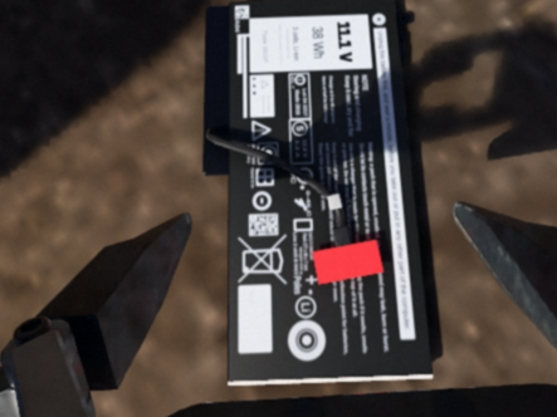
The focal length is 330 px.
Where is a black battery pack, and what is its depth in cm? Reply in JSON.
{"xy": [352, 112], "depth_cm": 15.5}
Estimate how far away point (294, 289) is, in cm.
14.1
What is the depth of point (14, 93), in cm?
16.6
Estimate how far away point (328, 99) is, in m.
0.157
